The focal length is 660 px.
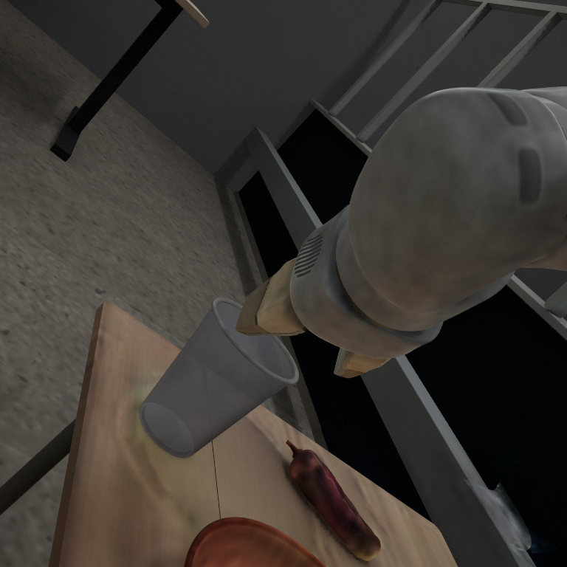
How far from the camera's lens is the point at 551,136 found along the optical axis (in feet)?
0.827

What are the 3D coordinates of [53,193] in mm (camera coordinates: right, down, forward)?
(-745, -293, 2143)

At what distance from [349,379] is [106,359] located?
1.745 metres

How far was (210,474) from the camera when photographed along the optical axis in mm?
620

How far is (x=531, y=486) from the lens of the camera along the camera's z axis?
5.054ft

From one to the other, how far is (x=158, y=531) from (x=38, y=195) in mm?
1733

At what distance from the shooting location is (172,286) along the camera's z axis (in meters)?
2.307

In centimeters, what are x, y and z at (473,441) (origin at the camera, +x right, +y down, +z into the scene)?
(50.1, 41.7, 174.4)

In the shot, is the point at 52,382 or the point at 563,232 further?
the point at 52,382

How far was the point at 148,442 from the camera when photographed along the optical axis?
584mm

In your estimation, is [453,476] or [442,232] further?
[453,476]

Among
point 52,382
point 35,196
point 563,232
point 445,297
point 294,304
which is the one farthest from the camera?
point 35,196

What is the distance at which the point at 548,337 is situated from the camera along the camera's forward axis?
176.7 cm

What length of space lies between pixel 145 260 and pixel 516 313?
1.226m

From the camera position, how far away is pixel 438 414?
5.509ft

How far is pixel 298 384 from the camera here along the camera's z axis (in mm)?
2493

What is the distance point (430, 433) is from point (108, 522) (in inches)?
47.43
